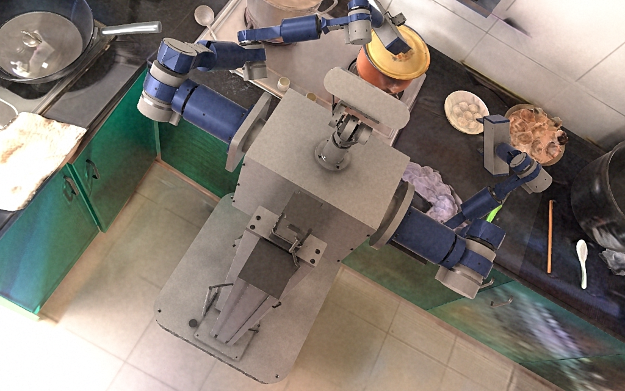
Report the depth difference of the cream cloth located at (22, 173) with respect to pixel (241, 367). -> -0.34m
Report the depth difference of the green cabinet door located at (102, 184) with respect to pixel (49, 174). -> 0.37m
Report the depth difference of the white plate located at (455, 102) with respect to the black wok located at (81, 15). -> 0.26m
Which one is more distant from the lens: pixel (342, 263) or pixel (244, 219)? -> Pixel (342, 263)
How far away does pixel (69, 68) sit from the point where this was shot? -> 1.37m
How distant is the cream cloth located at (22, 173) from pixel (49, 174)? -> 0.06m
